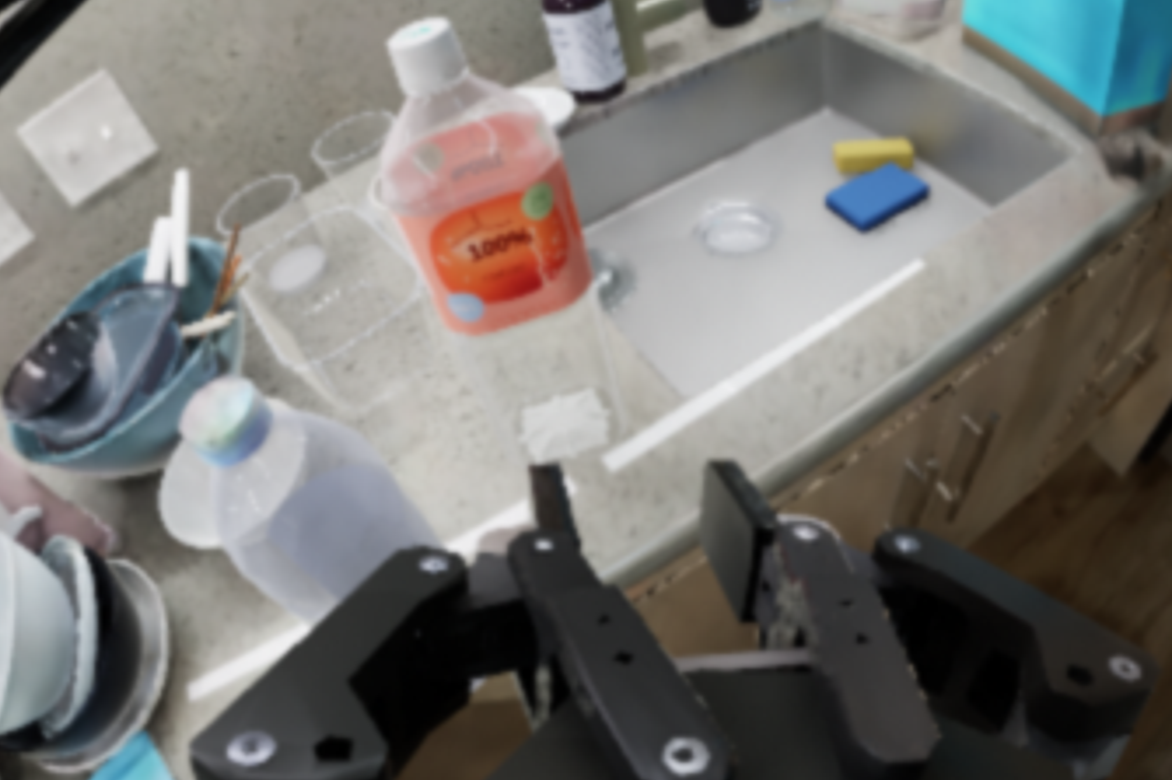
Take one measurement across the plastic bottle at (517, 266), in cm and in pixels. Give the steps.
Physical size ≈ 8.8 cm
Endpoints: (433, 306), (583, 236)
Size in pixels = √((583 - 433)² + (306 - 236)²) = 166 px
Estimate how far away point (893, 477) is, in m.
0.643
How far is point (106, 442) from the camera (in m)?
0.512
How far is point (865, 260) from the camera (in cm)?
73.4
